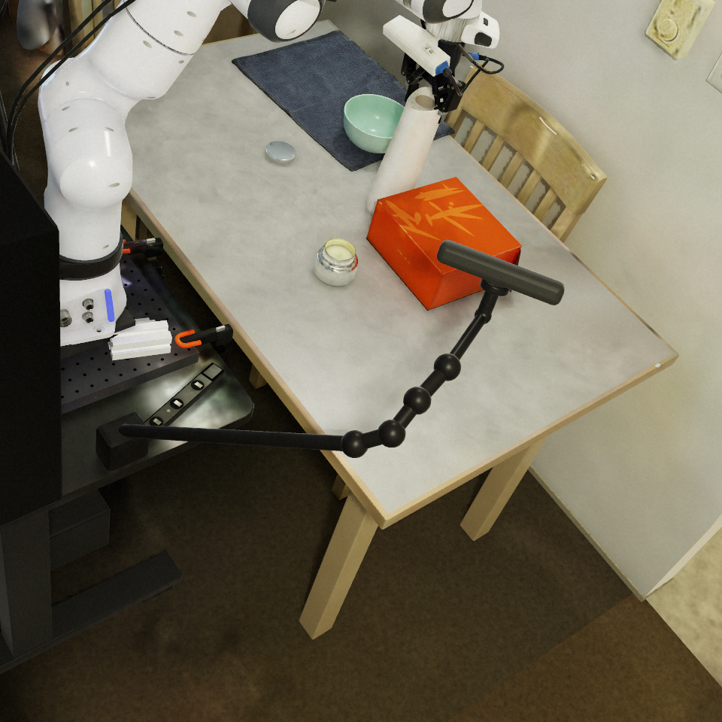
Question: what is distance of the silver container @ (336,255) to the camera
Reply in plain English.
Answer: I'd say 1.80 meters.

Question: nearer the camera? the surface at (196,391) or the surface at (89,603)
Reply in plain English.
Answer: The surface at (196,391) is the nearer one.

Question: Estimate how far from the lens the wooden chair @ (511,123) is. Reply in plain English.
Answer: Close to 2.14 meters.

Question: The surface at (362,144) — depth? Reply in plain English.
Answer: Roughly 2.04 meters from the viewpoint.

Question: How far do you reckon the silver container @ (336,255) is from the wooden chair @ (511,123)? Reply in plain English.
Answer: Roughly 0.61 meters in a straight line.

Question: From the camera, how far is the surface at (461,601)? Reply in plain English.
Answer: Roughly 2.31 meters from the viewpoint.

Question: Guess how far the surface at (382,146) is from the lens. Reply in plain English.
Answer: I'd estimate 2.04 meters.

